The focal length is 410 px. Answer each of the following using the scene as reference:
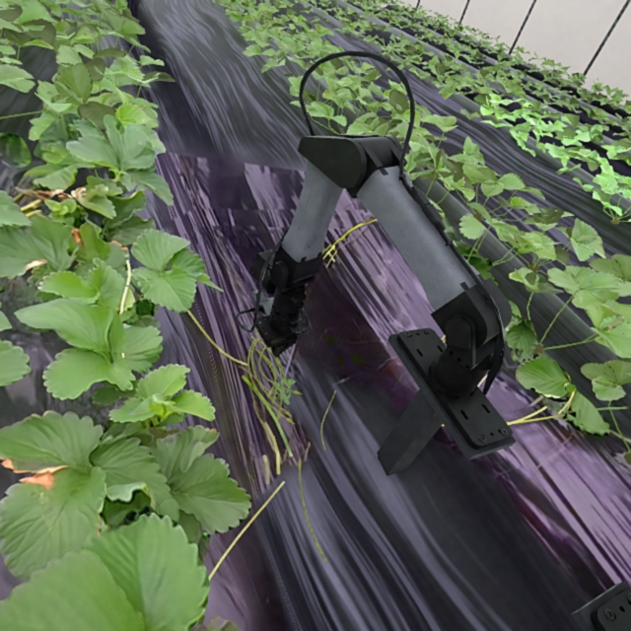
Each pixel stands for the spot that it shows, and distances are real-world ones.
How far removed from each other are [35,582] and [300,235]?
1.862 feet

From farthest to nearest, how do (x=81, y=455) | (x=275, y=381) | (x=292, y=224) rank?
(x=275, y=381), (x=292, y=224), (x=81, y=455)

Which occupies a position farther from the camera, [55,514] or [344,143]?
[344,143]

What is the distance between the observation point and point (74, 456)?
12.99 inches

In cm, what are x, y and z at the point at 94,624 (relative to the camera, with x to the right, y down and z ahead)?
(-12.4, 17.3, 23.1)

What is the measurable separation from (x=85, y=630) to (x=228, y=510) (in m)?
0.162

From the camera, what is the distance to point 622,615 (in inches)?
15.94

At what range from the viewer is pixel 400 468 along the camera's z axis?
728mm

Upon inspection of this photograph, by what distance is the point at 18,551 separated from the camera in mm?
266

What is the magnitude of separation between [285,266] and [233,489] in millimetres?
429

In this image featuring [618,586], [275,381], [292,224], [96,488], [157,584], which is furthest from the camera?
[275,381]

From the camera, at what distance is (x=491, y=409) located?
566 millimetres

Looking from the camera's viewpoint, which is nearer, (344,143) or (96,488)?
(96,488)

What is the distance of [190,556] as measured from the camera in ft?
0.949

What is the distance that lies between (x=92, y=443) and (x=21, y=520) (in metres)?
0.072

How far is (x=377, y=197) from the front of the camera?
551mm

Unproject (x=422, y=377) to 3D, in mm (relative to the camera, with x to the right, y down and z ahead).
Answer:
(153, 88, 593)

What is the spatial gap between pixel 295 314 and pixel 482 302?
41.1cm

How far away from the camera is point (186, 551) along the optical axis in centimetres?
29.1

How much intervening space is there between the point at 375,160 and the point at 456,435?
0.372m

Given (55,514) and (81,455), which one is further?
(81,455)

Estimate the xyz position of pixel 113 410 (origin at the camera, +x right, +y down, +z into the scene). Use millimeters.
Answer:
(-169, 80, 347)

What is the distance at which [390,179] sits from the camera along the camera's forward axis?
541mm
